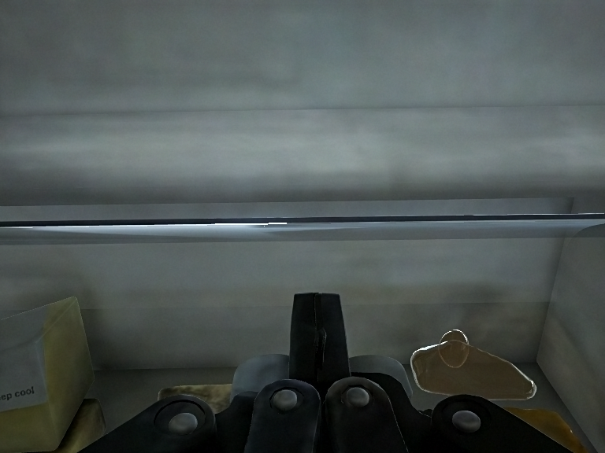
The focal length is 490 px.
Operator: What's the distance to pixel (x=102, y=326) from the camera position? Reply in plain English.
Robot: I'd estimate 10.9 in.
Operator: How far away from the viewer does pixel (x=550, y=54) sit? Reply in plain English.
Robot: Estimated at 7.2 in.
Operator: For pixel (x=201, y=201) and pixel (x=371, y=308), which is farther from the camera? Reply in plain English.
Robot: Pixel (x=371, y=308), it's more distant.
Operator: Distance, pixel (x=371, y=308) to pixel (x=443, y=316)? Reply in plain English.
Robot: It's about 1.6 in.
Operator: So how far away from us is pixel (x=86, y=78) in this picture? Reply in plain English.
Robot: Looks like 7.2 in.
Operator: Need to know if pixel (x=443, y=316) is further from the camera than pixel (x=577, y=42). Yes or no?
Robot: Yes
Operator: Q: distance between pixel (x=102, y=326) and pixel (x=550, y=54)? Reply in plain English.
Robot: I'd say 10.1 in.
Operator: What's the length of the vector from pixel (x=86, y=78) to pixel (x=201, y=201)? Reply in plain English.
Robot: Approximately 2.7 in.
